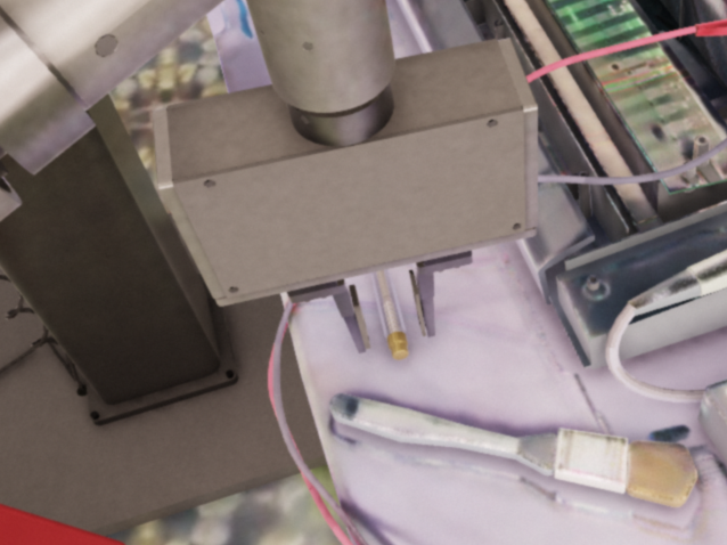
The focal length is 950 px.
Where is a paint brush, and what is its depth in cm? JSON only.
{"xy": [618, 470], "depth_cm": 46.6}
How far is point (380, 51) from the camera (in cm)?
34.2
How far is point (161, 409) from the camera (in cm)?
125.2
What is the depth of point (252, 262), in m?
0.41
